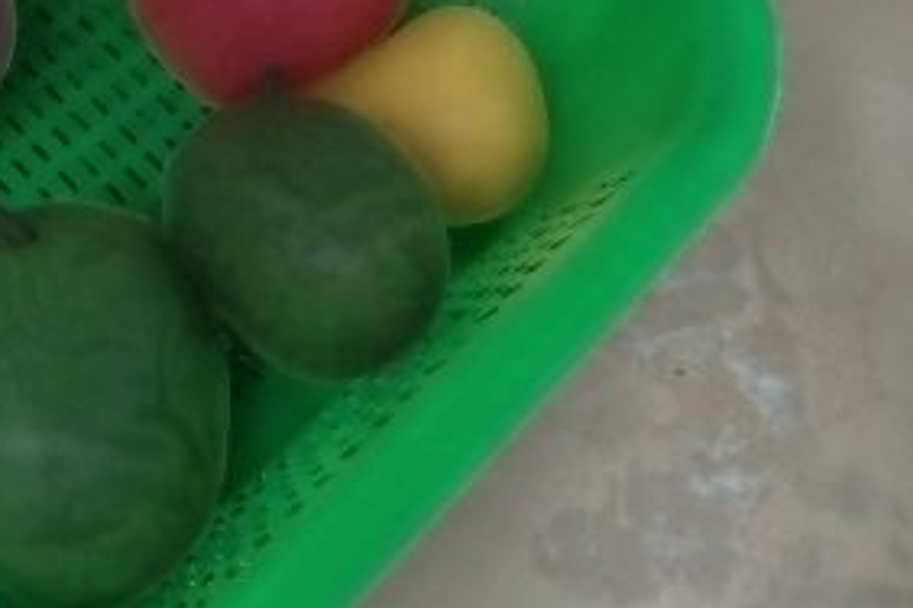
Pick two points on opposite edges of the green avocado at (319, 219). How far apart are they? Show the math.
Physical span: about 5.3 cm
Edge pixels: (223, 316), (397, 142)
Apparent span = sqrt((397 - 223)^2 + (316 - 142)^2) = 246 px
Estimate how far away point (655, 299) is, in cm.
29.8
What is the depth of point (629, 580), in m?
0.274
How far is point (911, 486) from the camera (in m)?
0.308
